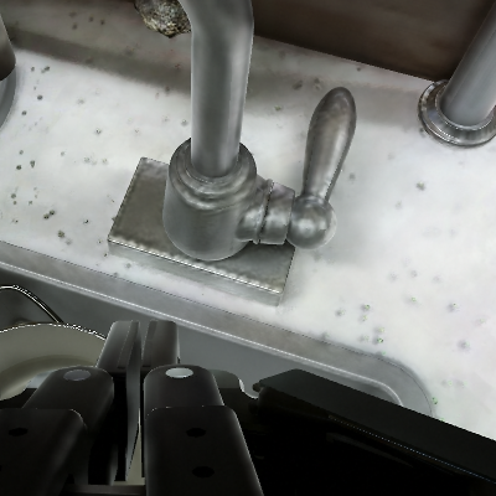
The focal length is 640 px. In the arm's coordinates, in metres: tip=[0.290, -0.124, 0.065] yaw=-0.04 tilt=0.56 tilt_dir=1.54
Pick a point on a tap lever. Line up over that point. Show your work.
Tap lever: pixel (339, 119)
Spot straight below the gripper: (167, 439)
Gap right in the picture ≈ 0.078 m
Gap up in the picture ≈ 0.131 m
Picture right, in the arm's axes = (cos(yaw), sin(yaw)) = (cos(-0.04), sin(-0.04)) = (0.999, -0.040)
Picture up, in the arm's axes = (-sin(yaw), cos(yaw)) = (0.040, 0.999)
Move = gap right × picture right + gap up × picture up = 0.078 × (0.999, -0.040) + 0.131 × (0.040, 0.999) = (0.083, 0.128) m
Target = tip + move = (0.290, -0.124) + (0.083, 0.128) = (0.373, 0.004) m
Distance to move = √(0.083² + 0.128²) = 0.153 m
Lined up before the move (within 0.02 m)? 0.153 ≥ 0.02, so no
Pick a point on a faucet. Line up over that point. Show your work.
Faucet: pixel (223, 113)
Spot straight below the gripper: (167, 439)
Gap right in the picture ≈ 0.022 m
Gap up in the picture ≈ 0.095 m
Picture right, in the arm's axes = (cos(yaw), sin(yaw)) = (cos(-0.04), sin(-0.04)) = (0.999, -0.040)
Picture up, in the arm's axes = (-sin(yaw), cos(yaw)) = (0.040, 0.999)
Move = gap right × picture right + gap up × picture up = 0.022 × (0.999, -0.040) + 0.095 × (0.040, 0.999) = (0.026, 0.094) m
Target = tip + move = (0.290, -0.124) + (0.026, 0.094) = (0.316, -0.030) m
Distance to move = √(0.026² + 0.094²) = 0.098 m
Lined up before the move (within 0.02 m)? 0.098 ≥ 0.02, so no
